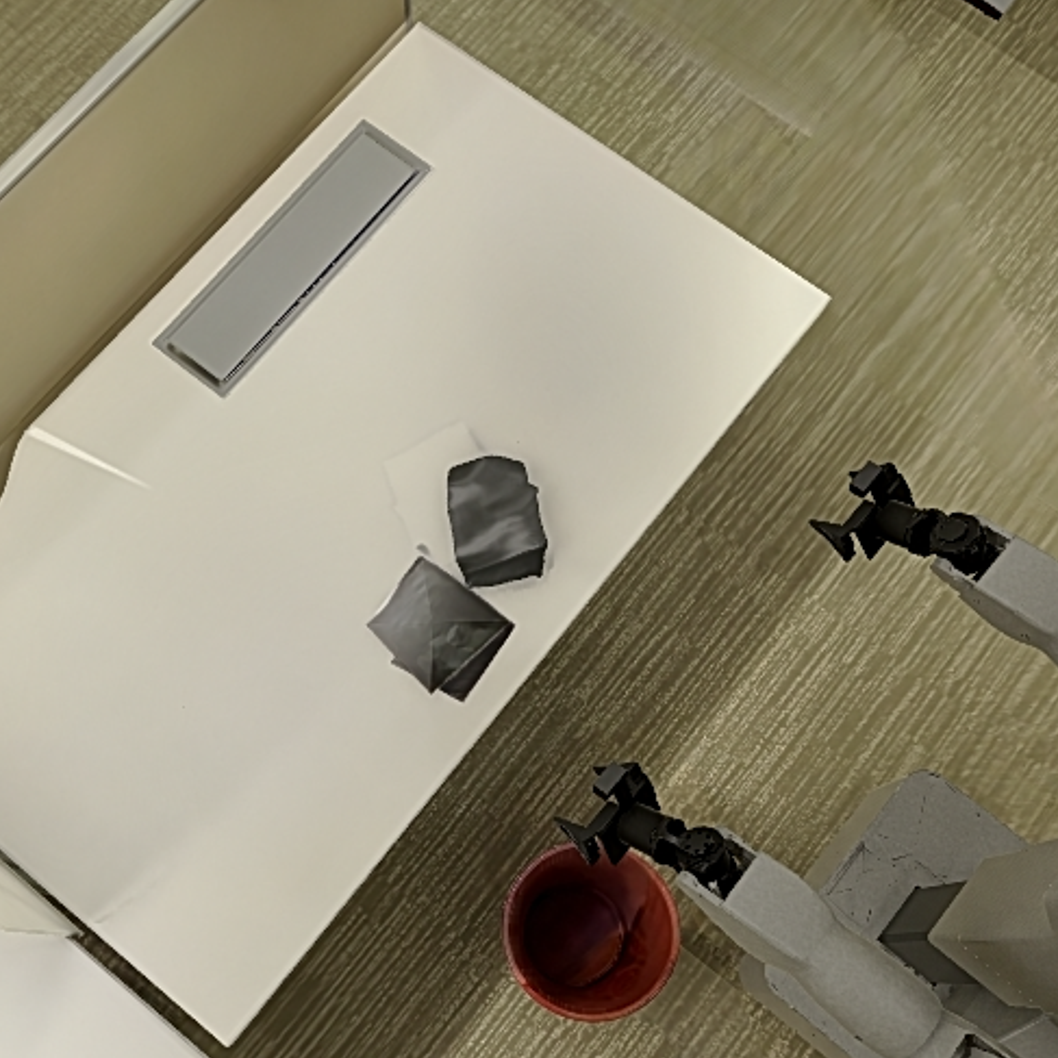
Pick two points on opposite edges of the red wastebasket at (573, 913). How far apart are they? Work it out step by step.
Real size ≈ 30.2 cm
Edges: (526, 866), (656, 996)
Apparent size = √((656 − 526)² + (996 − 866)²) = 184 px
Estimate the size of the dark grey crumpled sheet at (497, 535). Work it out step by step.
Real size ≈ 18.8 cm
Edges: (484, 456), (506, 582)
Apparent size = √((506 − 484)² + (582 − 456)²) = 128 px
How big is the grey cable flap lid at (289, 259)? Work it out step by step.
Real size ≈ 45.6 cm
Edges: (195, 360), (390, 152)
Apparent size = √((390 − 195)² + (360 − 152)²) = 285 px
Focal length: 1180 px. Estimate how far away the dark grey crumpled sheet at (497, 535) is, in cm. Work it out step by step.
Depth = focal length × real size / apparent size = 1180 × 18.8 / 128 = 173.3 cm
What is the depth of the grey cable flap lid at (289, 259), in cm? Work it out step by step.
Depth = focal length × real size / apparent size = 1180 × 45.6 / 285 = 188.8 cm
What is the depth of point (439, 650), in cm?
164.2
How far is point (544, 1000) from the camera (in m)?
1.98
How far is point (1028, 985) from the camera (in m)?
1.59
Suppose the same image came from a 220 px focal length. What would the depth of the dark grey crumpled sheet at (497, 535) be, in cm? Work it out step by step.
Depth = focal length × real size / apparent size = 220 × 18.8 / 128 = 32.3 cm
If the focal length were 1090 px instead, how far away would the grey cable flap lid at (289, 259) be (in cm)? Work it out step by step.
Depth = focal length × real size / apparent size = 1090 × 45.6 / 285 = 174.4 cm
